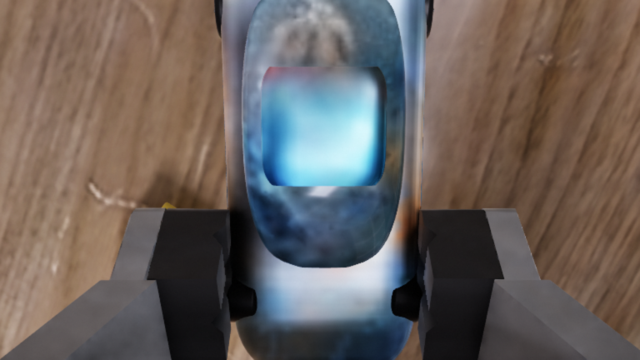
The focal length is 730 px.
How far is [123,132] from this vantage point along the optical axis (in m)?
0.23

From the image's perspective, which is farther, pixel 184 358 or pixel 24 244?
pixel 24 244

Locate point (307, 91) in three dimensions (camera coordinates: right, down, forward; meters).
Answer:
(-0.002, -0.012, 0.099)

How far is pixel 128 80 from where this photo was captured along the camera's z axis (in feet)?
0.73

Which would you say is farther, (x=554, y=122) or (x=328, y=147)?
(x=554, y=122)

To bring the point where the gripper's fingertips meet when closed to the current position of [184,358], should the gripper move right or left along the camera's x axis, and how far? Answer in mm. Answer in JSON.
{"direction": "left", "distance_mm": 21}

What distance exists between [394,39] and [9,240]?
176mm

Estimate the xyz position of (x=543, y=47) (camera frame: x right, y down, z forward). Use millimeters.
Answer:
(68, -40, 220)

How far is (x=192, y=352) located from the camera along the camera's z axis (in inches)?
4.22

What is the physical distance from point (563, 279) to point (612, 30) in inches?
3.15

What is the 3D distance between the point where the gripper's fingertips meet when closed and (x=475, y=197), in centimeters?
12.2

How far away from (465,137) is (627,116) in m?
0.05

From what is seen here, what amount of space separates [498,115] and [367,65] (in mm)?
134

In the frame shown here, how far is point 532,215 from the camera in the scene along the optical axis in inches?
9.13

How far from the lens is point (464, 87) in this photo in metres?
0.22

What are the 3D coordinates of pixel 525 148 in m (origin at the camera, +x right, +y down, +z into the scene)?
(0.064, -0.010, 0.227)

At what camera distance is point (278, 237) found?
0.11 meters

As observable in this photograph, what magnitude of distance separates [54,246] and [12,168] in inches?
1.09

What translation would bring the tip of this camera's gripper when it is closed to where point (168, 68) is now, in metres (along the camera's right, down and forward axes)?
(-0.047, -0.043, 0.102)

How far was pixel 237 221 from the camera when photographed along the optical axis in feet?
0.36

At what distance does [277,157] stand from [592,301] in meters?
0.17

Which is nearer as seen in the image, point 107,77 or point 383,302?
point 383,302

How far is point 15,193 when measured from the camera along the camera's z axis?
0.23m

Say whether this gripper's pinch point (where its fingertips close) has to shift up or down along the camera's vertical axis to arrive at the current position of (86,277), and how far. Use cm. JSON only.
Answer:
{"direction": "down", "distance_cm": 2.3}

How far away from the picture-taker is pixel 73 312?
9.2cm
